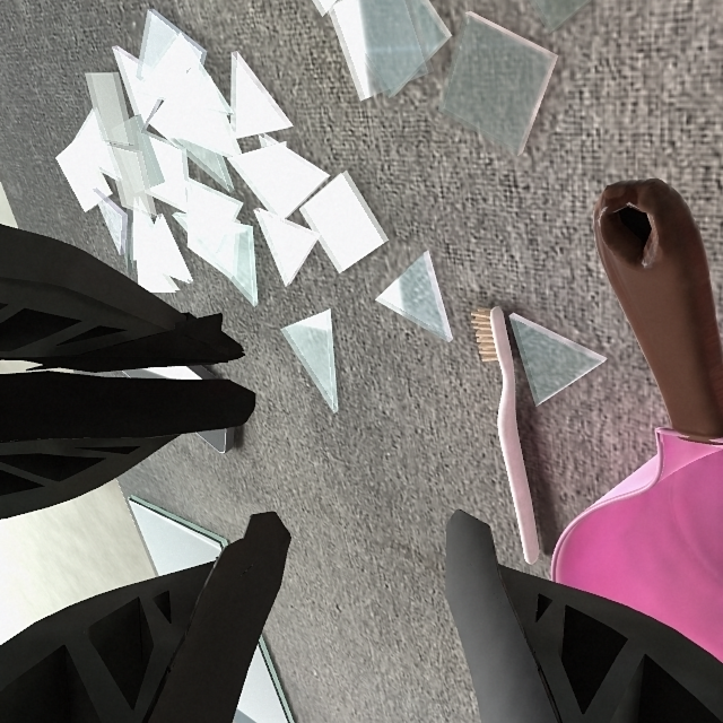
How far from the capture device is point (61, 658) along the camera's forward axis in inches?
3.08

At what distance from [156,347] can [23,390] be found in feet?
0.133

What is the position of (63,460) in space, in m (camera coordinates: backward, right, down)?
(-0.180, -0.067, 0.022)

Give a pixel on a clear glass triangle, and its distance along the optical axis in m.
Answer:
(315, 358), 0.574 m

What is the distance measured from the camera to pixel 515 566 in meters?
0.544

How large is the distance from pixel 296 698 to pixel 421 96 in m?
0.717

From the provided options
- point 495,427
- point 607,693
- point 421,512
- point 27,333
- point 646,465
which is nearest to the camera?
point 607,693

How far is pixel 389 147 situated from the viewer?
448 mm

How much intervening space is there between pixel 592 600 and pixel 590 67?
1.028 feet

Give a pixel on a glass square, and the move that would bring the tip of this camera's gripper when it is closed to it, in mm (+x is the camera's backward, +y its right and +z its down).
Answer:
(341,214), offset (-365, -10, -117)

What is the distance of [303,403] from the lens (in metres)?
0.620

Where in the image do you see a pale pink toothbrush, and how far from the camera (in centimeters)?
[514, 463], 48.1 centimeters

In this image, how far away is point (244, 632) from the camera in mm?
104

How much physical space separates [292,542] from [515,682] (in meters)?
0.672

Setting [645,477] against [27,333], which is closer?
[27,333]

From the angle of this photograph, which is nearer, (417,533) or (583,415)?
(583,415)

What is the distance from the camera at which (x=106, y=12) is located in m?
0.556

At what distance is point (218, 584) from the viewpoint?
0.300ft

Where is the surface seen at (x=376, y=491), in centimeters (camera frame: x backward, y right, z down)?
(-61.1, 1.2, 10.0)

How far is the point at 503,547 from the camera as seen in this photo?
543 mm
